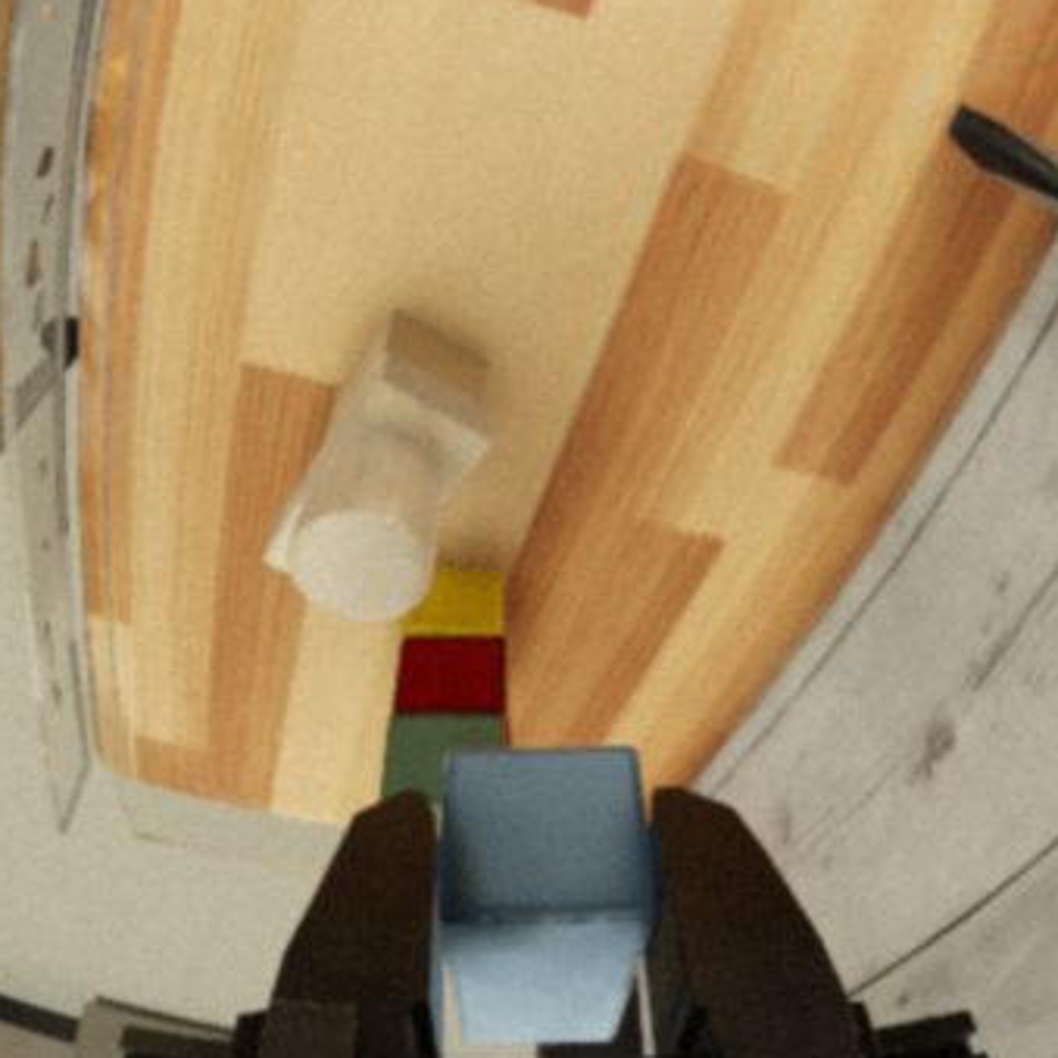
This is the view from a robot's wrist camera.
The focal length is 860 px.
- the white wooden cylinder tip-to-tip length (cm): 4.0
- required jaw opening for the white wooden cylinder (cm): 2.7
- sensor-to-white wooden cylinder distance (cm): 15.8
